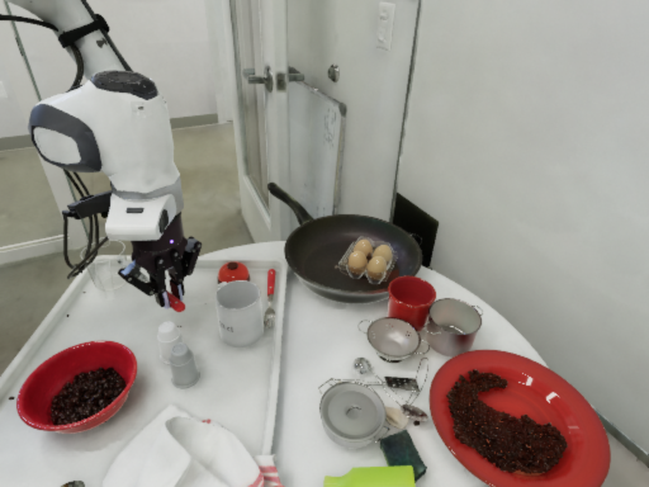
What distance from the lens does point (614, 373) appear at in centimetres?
80.9

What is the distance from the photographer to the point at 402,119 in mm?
1213

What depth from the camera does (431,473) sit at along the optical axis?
1.935 ft

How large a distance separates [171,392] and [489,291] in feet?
2.544

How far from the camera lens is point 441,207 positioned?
3.739 feet

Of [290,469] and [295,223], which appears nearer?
[290,469]

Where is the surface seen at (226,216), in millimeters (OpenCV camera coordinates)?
(-608, -169, 2573)

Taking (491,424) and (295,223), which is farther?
(295,223)

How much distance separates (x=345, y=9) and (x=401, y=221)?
0.704m

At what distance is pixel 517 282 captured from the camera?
966 millimetres

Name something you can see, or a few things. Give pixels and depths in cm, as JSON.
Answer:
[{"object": "red plate", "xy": [526, 396], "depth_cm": 69.8}]

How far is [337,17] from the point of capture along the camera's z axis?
1387 mm

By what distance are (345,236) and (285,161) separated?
54.6 cm

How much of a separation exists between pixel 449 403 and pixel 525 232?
44.6 centimetres

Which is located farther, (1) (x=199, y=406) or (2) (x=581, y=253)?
(2) (x=581, y=253)

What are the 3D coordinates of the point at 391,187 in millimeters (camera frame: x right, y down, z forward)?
(216, -183, 1346)

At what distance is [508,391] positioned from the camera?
2.311ft

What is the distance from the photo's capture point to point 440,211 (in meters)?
1.148
